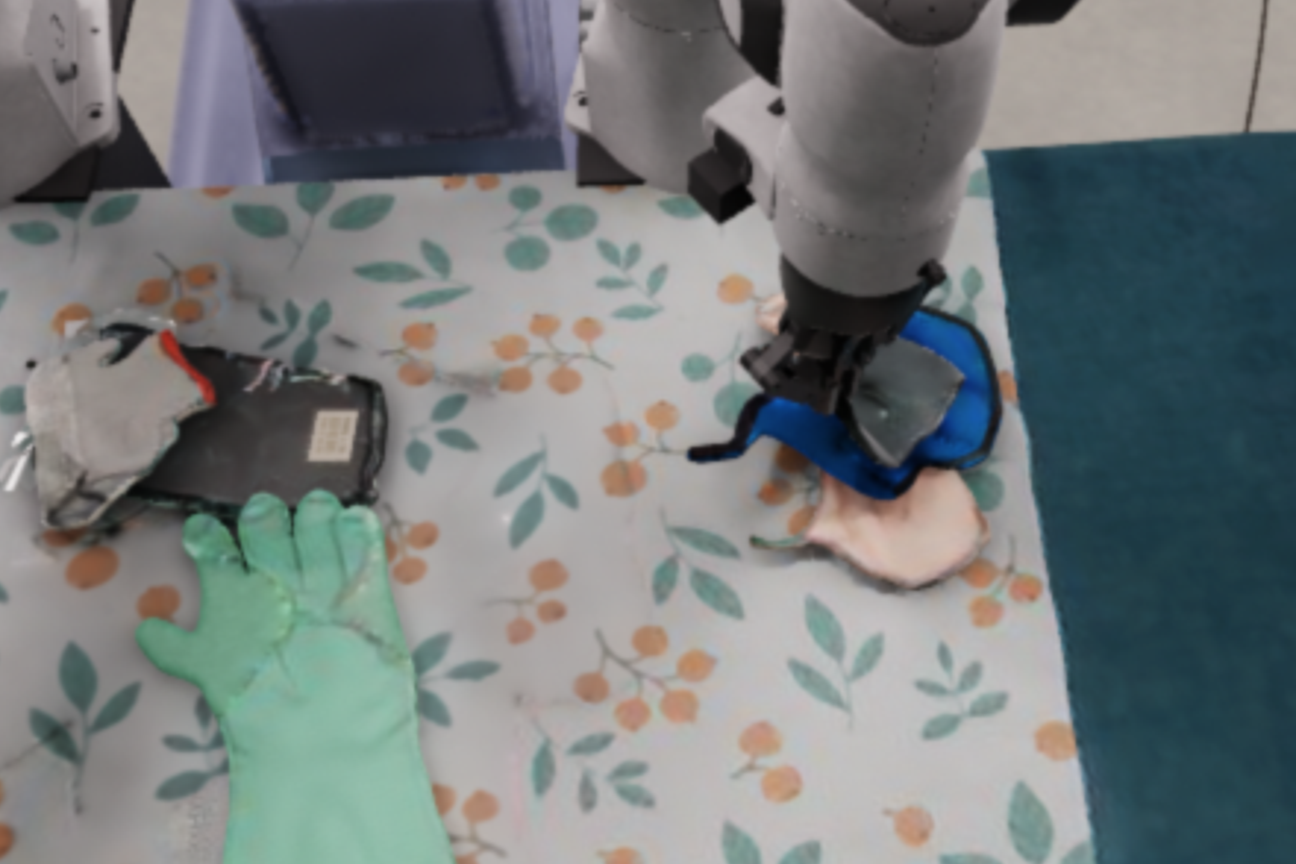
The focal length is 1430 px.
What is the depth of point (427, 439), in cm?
90.1
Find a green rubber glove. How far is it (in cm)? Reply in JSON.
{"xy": [315, 621], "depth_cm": 83.4}
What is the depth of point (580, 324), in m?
0.95
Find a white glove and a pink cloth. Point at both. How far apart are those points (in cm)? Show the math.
White glove: pixel (86, 407), depth: about 87.3 cm
Pink cloth: pixel (880, 539), depth: about 87.3 cm
Gap across the image: about 49.2 cm
Depth gap = 87.3 - 87.3 = 0.0 cm
Distance = sqrt(gap across the image^2 + depth gap^2) = sqrt(49.2^2 + 0.0^2) = 49.2 cm
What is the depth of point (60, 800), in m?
0.79
